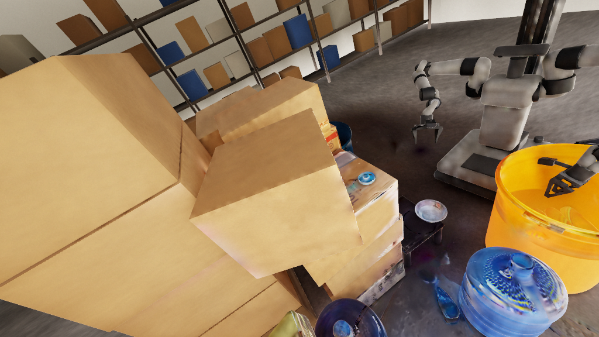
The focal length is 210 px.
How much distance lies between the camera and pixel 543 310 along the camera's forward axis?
0.664 metres

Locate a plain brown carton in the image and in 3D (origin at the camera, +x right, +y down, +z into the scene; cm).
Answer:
(288, 167), at (-2.4, -0.3, 45.2)

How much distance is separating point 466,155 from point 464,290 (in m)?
0.880

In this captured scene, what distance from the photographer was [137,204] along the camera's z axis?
47.4 cm

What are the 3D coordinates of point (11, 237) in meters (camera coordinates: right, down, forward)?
(-0.548, 0.132, 0.402)

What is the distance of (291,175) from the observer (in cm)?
42.6

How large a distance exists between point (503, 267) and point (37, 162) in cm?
129.2

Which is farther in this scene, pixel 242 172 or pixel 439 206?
pixel 439 206

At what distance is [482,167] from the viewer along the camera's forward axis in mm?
1284

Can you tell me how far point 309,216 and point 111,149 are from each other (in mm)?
418

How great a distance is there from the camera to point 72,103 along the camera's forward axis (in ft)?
1.169

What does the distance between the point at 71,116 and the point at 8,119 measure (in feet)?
0.247

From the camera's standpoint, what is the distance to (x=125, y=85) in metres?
0.529

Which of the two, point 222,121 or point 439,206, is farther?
point 439,206

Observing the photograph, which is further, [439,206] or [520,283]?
[439,206]

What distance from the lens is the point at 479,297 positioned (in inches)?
30.22

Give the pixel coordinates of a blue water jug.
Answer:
(511,280)

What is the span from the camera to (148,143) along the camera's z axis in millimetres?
456

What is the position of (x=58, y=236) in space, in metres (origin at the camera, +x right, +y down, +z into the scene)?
(-0.496, 0.139, 0.435)
